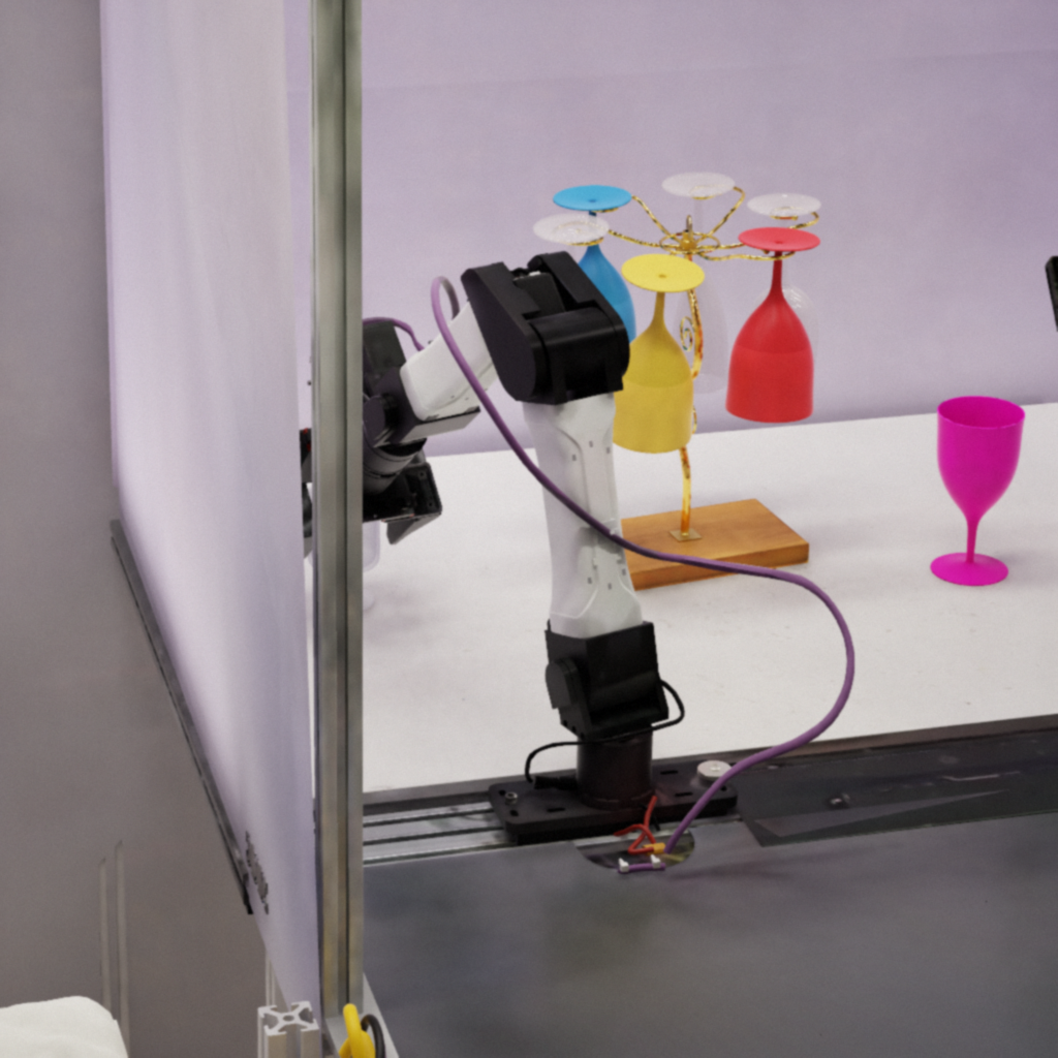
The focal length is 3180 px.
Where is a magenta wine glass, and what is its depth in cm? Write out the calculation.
Location: (978, 440)
Edge pixels: (973, 585), (981, 395)
Size in pixels = √((981 − 973)² + (585 − 395)²) = 190 px
Real size ≈ 18.4 cm
Distance = focal length × real size / size in pixels = 3180 × 18.4 / 190 = 308.0 cm
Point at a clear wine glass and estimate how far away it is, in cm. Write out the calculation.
Location: (788, 201)
Edge pixels: (747, 205), (821, 205)
Size in pixels = 821 − 747 = 74 px
Real size ≈ 7.0 cm
Distance = focal length × real size / size in pixels = 3180 × 7.0 / 74 = 300.8 cm
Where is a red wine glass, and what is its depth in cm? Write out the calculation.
Location: (769, 359)
Edge pixels: (735, 339), (809, 342)
Size in pixels = √((809 − 735)² + (342 − 339)²) = 74 px
Real size ≈ 6.9 cm
Distance = focal length × real size / size in pixels = 3180 × 6.9 / 74 = 296.5 cm
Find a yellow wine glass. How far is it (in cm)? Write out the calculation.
Location: (651, 405)
Edge pixels: (652, 453), (663, 254)
Size in pixels = √((663 − 652)² + (453 − 254)²) = 199 px
Real size ≈ 18.3 cm
Distance = focal length × real size / size in pixels = 3180 × 18.3 / 199 = 292.4 cm
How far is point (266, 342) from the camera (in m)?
2.283
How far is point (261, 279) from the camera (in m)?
2.274
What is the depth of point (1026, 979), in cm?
241.4
